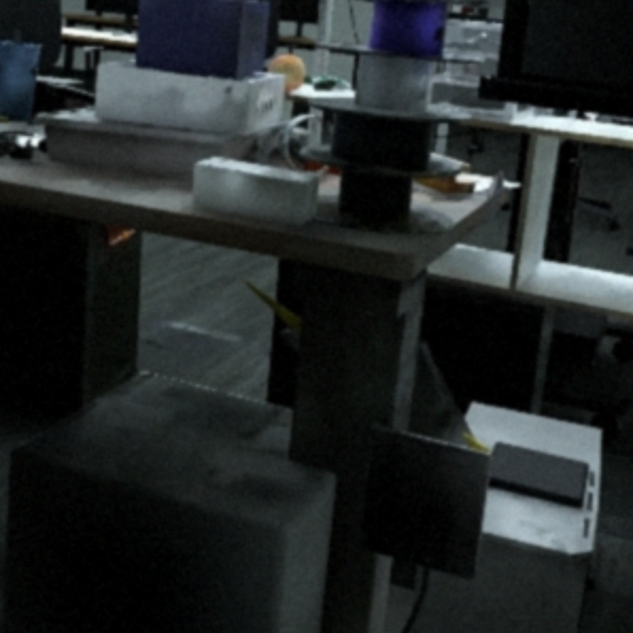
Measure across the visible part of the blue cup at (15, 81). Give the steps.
Real size ≈ 13.9 cm
Edges: (15, 42), (15, 121)
Apparent size = 121 - 42 = 79 px
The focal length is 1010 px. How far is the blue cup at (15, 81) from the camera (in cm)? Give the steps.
Distance = focal length * real size / apparent size = 1010 * 13.9 / 79 = 177.7 cm
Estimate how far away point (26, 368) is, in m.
2.382
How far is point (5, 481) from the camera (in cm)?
208.9
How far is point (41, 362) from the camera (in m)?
2.371
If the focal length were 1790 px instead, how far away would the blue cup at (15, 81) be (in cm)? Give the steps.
Distance = focal length * real size / apparent size = 1790 * 13.9 / 79 = 314.9 cm
